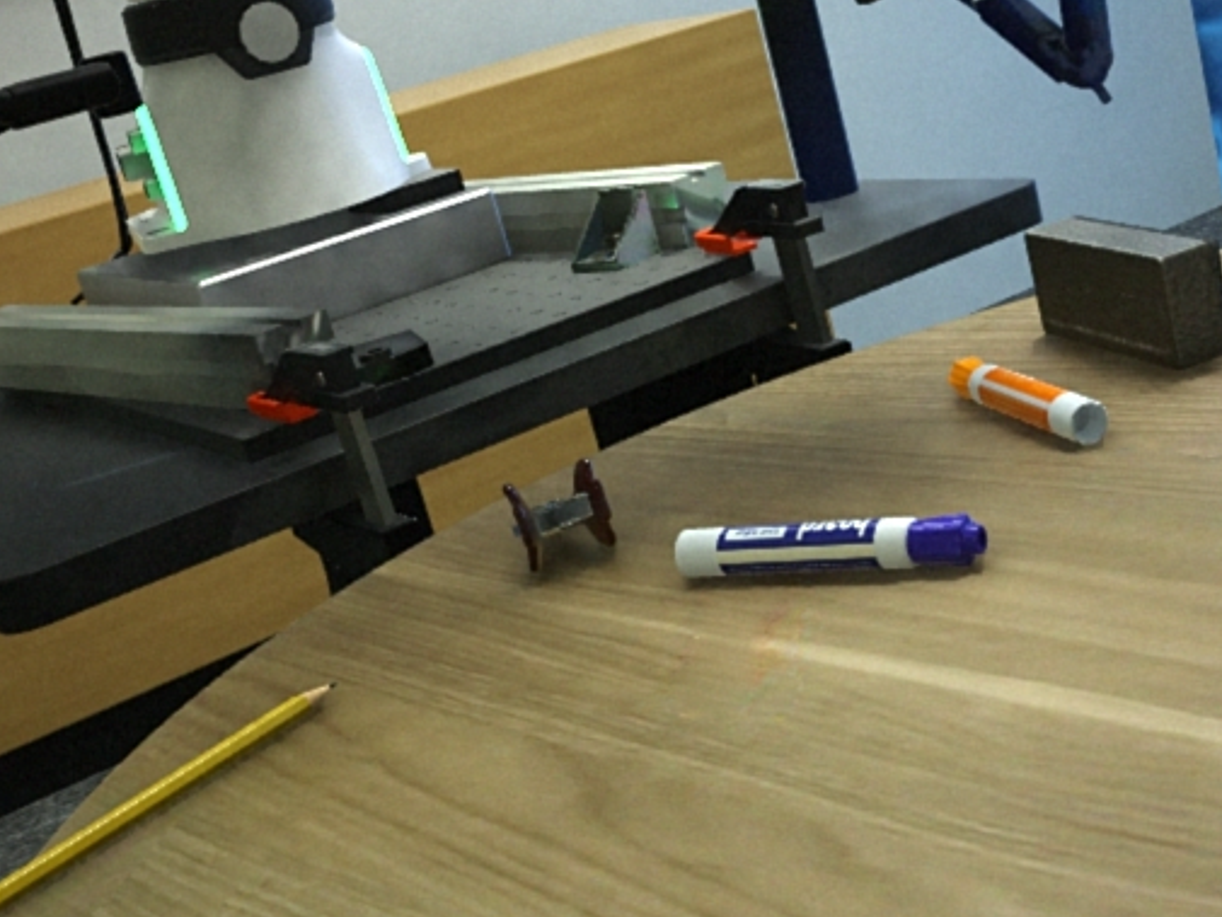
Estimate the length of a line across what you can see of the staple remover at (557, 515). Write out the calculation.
Actual size ~ 3.8 cm
Endpoints: (513, 531), (607, 499)
Size in the image = sqrt((607 - 513)**2 + (531 - 499)**2) = 99 px
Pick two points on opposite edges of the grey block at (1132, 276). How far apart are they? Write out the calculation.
Actual size ~ 5.5 cm
Endpoints: (1120, 352), (1140, 227)
Size in the image = sqrt((1140 - 1120)**2 + (352 - 227)**2) = 127 px
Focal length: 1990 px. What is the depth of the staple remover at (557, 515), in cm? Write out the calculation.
Distance = focal length * actual size / size in the image = 1990 * 3.8 / 99 = 76.4 cm
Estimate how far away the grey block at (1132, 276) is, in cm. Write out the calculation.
Distance = focal length * actual size / size in the image = 1990 * 5.5 / 127 = 86.2 cm
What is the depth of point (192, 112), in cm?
116.9
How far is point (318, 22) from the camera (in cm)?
118.6
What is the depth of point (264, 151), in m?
1.173
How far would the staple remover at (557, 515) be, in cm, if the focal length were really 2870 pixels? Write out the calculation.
Distance = focal length * actual size / size in the image = 2870 * 3.8 / 99 = 110.2 cm
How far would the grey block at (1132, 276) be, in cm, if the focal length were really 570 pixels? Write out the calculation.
Distance = focal length * actual size / size in the image = 570 * 5.5 / 127 = 24.7 cm
